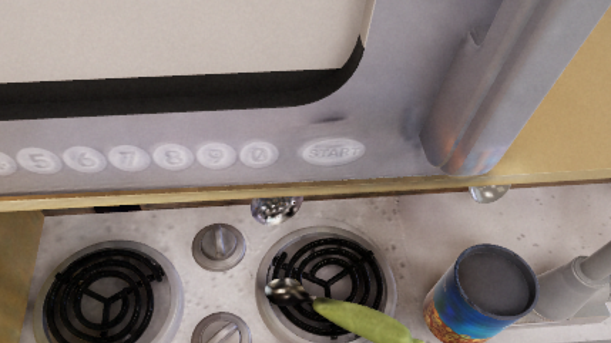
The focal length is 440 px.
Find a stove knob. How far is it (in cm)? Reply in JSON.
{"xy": [217, 342], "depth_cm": 37.6}
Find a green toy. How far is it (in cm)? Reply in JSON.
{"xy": [363, 323], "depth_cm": 37.3}
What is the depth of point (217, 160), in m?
0.17
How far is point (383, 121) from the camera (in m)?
0.16
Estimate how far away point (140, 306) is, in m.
0.39
